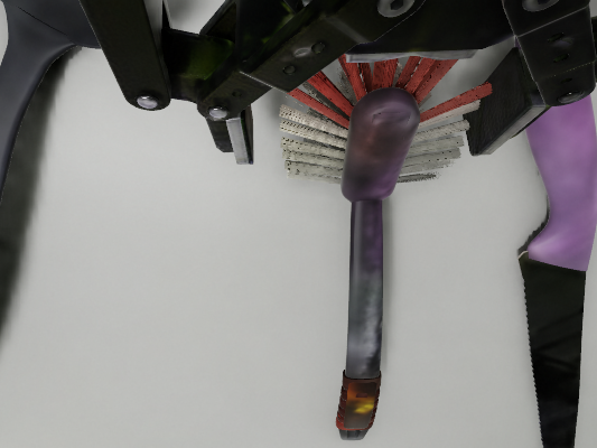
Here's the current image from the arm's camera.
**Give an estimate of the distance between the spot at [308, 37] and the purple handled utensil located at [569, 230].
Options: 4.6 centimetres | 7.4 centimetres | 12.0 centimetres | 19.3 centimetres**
19.3 centimetres

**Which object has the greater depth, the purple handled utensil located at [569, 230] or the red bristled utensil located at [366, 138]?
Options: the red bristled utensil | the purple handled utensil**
the purple handled utensil

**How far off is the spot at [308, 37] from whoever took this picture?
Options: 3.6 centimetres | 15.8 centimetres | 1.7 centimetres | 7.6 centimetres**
7.6 centimetres

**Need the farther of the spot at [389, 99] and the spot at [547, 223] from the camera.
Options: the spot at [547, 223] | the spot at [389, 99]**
the spot at [547, 223]

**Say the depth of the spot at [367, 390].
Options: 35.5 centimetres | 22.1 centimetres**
22.1 centimetres

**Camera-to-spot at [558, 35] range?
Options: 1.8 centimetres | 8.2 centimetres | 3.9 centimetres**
8.2 centimetres

